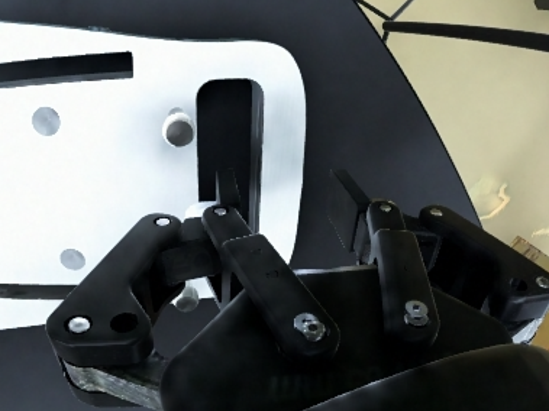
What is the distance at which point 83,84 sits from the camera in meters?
0.127

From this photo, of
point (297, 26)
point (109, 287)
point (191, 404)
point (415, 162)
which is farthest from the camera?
point (415, 162)

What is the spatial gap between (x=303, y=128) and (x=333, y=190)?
0.100 ft

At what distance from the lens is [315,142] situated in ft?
0.629

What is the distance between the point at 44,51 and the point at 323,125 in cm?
13.6

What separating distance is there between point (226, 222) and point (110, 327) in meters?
0.051

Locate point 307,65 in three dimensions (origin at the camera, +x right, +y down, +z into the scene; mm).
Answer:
(17, -66, 171)

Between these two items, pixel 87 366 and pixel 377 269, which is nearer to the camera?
pixel 87 366

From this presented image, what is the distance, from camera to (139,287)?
0.093 metres

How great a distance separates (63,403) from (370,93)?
315mm

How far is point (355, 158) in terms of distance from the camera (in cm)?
20.3

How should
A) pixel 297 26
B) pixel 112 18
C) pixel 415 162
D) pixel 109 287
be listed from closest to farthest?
pixel 109 287 < pixel 112 18 < pixel 297 26 < pixel 415 162

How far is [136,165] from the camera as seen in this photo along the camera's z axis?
149 millimetres

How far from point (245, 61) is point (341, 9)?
2.42 inches

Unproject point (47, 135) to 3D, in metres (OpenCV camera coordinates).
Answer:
(-0.093, -0.027, 0.132)

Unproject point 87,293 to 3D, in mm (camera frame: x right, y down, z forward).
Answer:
(-43, 22, 79)

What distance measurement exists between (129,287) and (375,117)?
0.157 meters

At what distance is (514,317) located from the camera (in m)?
0.088

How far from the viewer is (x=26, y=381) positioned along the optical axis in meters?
0.223

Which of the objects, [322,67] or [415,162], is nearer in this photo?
[322,67]

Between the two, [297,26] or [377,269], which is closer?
[377,269]

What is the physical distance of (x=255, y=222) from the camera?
7.29 inches

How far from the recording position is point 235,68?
142 mm
